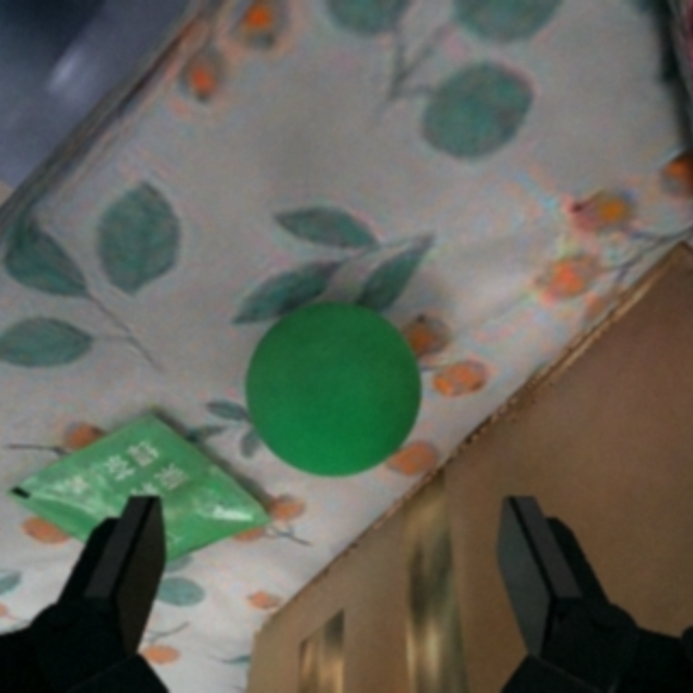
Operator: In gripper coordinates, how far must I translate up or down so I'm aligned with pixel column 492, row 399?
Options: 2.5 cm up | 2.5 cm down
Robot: 2.5 cm down
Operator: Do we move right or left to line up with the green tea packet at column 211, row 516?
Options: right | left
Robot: left
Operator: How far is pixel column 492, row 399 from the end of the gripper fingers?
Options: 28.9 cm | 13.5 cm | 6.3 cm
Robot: 13.5 cm
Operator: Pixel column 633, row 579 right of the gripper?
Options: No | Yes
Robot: Yes
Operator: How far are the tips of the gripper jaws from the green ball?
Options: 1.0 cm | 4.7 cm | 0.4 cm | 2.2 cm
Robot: 4.7 cm
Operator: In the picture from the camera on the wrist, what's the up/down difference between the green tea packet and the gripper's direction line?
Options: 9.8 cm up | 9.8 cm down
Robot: 9.8 cm down
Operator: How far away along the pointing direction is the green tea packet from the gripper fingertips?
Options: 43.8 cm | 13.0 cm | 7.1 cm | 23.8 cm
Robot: 13.0 cm
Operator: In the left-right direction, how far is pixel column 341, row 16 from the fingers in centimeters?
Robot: 0.3 cm to the right
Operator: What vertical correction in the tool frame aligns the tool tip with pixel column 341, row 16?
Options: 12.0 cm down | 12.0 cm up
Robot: 12.0 cm up
